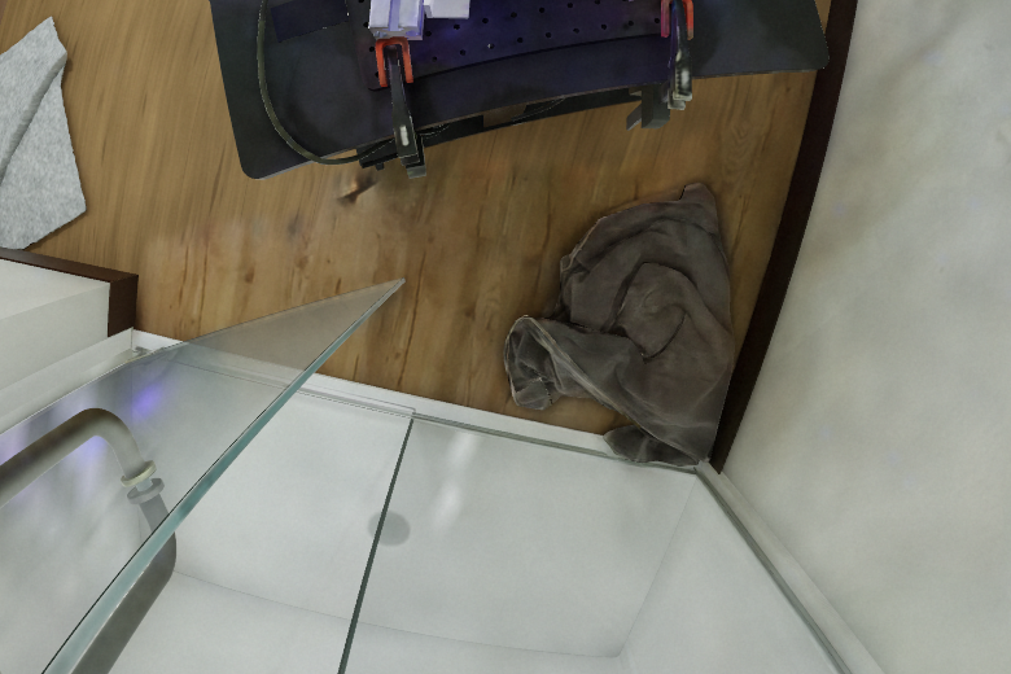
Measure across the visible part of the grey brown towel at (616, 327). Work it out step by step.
Actual span ≈ 57.0 cm
Endpoints: (609, 215), (626, 458)
Span in the image = √((626 − 609)² + (458 − 215)²) = 244 px
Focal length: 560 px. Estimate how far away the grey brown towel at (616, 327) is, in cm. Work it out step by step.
Depth = focal length × actual span ÷ span in the image = 560 × 57.0 ÷ 244 = 130.8 cm
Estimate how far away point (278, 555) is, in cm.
139.7
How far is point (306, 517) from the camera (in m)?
1.368
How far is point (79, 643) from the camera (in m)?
0.158
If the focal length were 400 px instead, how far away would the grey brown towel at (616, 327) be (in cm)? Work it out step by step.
Depth = focal length × actual span ÷ span in the image = 400 × 57.0 ÷ 244 = 93.4 cm
